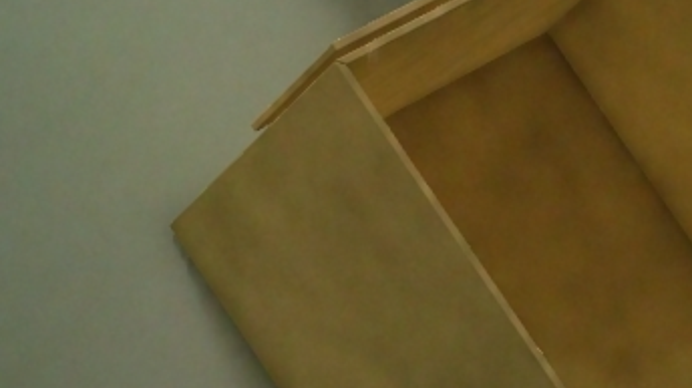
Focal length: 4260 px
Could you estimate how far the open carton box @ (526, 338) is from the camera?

Depth: 5.6 ft.

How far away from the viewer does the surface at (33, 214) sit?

It's about 6.0 ft away.

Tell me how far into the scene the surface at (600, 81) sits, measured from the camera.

Depth: 6.5 ft.

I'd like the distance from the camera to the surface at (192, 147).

Roughly 6.1 ft from the viewpoint.

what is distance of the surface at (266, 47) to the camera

Roughly 6.3 ft.

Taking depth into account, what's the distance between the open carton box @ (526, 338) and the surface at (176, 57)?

That's roughly 0.9 ft.

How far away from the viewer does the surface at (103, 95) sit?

Estimated at 6.1 ft.

